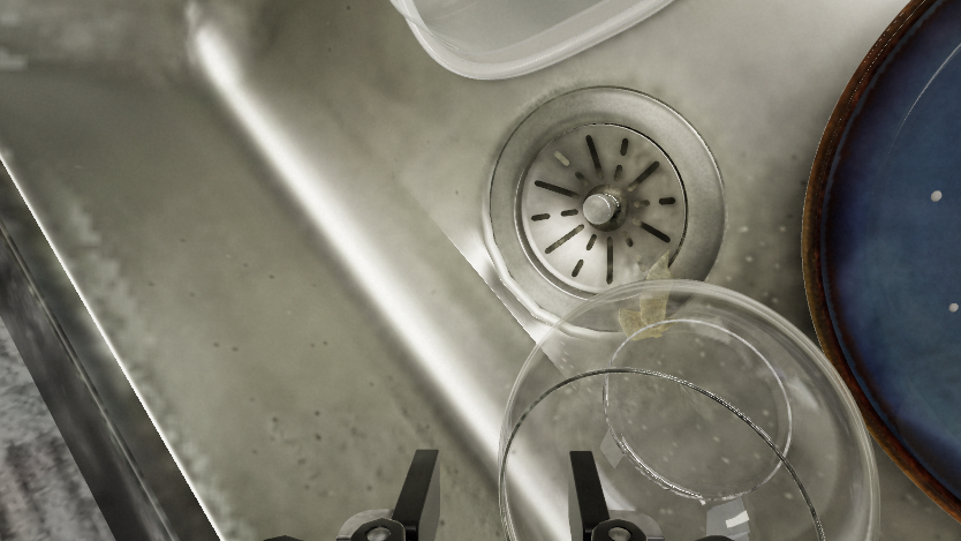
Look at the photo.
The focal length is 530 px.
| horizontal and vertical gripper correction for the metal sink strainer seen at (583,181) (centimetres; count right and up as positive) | 3.8, 9.2 |
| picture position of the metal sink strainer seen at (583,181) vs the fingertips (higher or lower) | higher |
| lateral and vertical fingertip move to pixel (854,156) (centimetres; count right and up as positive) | 11.7, 9.9 |
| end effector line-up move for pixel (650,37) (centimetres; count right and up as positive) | 6.2, 15.3 |
